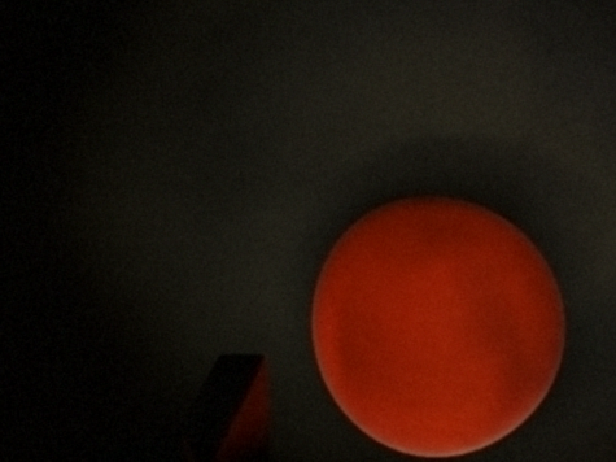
<question>Which is the closer one to the gripper tips, pixel (94, 81) or the round red toy located at (444, 293)?
a. pixel (94, 81)
b. the round red toy located at (444, 293)</question>
<answer>b</answer>
<question>how far is pixel (189, 240) away from the gripper tips
a. 6.2 cm
b. 0.8 cm
c. 3.1 cm
d. 1.6 cm</question>
<answer>a</answer>
